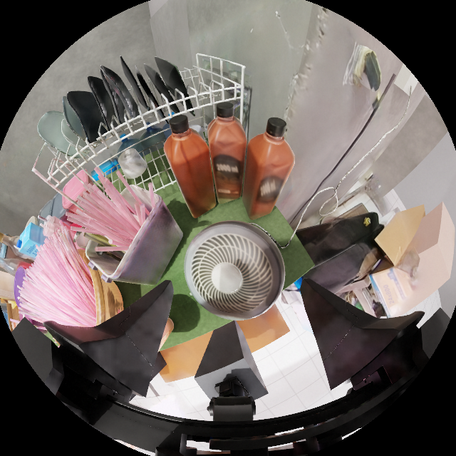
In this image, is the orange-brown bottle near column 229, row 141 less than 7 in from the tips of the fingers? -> no
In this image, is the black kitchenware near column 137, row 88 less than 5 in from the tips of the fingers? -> no
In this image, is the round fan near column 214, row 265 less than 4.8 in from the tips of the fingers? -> no
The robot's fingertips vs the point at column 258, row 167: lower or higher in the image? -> lower
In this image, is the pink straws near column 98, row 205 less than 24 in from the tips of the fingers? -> yes
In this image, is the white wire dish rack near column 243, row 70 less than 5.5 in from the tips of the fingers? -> no
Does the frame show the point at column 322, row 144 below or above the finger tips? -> above
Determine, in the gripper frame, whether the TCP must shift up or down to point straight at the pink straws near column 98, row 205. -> up
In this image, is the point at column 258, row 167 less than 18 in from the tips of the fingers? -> yes
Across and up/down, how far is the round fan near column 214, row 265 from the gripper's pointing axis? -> left: 1.2 in, then down: 3.7 in
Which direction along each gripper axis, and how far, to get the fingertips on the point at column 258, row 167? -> right: 1.8 in, then up: 2.8 in, then forward: 8.0 in
